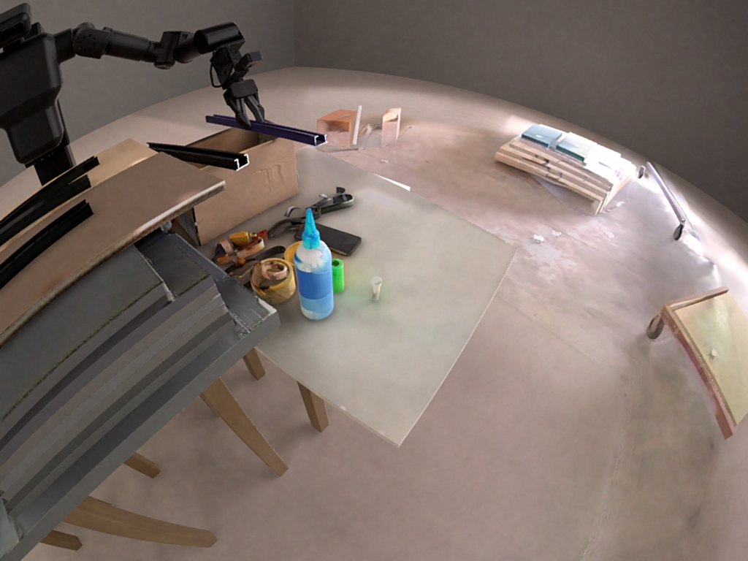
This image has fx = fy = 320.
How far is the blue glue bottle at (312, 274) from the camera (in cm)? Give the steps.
True span ≈ 5.9 cm
Opposite edges: (296, 277), (332, 272)
Span in the image = √((332 − 296)² + (277 − 272)²) = 36 px
Depth = focal length × true span ÷ span in the image = 320 × 5.9 ÷ 36 = 52.4 cm
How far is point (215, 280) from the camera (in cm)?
50.6
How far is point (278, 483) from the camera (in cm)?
94.3
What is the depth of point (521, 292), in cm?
168.1
